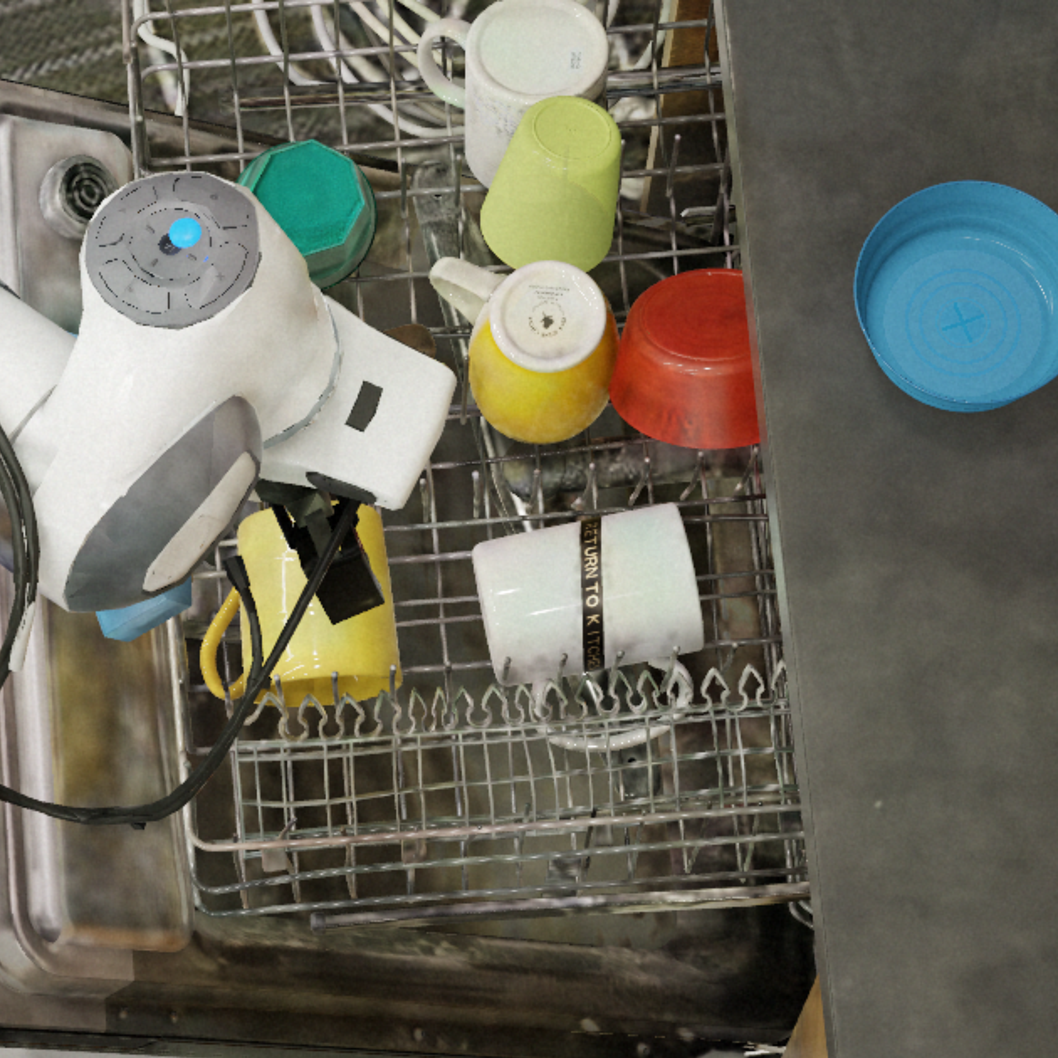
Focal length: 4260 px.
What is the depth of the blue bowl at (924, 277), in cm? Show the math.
True size ≈ 12.1 cm
Edge pixels: (963, 181), (963, 411)
Size in the image = 411 − 181 = 230 px
Distance from the camera = focal length × true size / size in the image = 4260 × 12.1 / 230 = 224.1 cm
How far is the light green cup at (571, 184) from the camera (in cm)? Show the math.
True size ≈ 7.1 cm
Edge pixels: (493, 178), (617, 189)
Size in the image = √((617 − 493)² + (189 − 178)²) = 124 px
Distance from the camera = focal length × true size / size in the image = 4260 × 7.1 / 124 = 243.9 cm
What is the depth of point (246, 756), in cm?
229.0
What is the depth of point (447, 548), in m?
2.712
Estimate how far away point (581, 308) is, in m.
2.352
